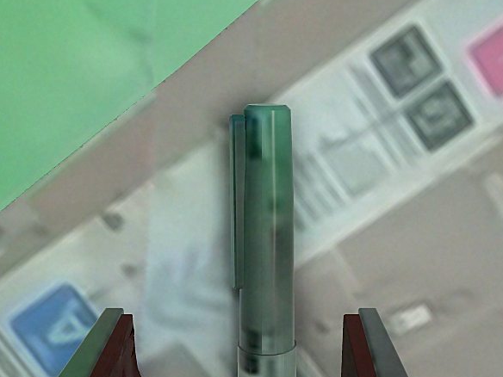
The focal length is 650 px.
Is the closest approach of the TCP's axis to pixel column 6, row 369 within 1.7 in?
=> No.
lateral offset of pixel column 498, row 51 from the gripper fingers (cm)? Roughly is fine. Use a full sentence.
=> Taken left-right from the claw, pixel column 498, row 51 is located 6 cm to the right.
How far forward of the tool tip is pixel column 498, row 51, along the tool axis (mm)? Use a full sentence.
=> The remaining forward travel before the fingers are even with pixel column 498, row 51 is 42 mm.
